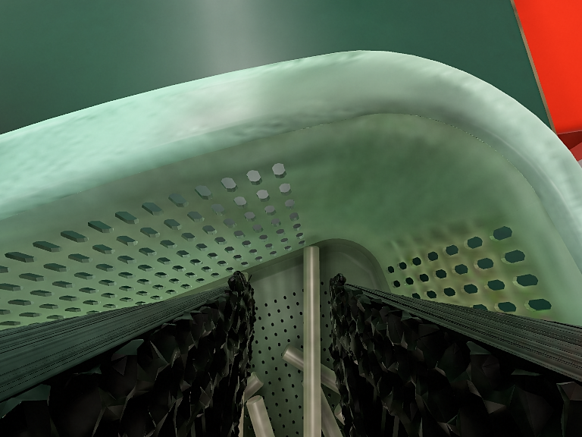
Input: From where this photo was taken, how far away is pixel (470, 257)?
Output: Roughly 0.087 m
Input: What's the range from the camera to the silver rod at pixel (314, 369)?
Output: Roughly 0.110 m
Input: Give me the range from the camera to pixel (241, 278).
Output: Roughly 0.074 m
Input: Distance of pixel (259, 307) from the lens?
Output: Roughly 0.133 m
Input: How far back from the lens is pixel (88, 116)?
Output: Roughly 0.059 m
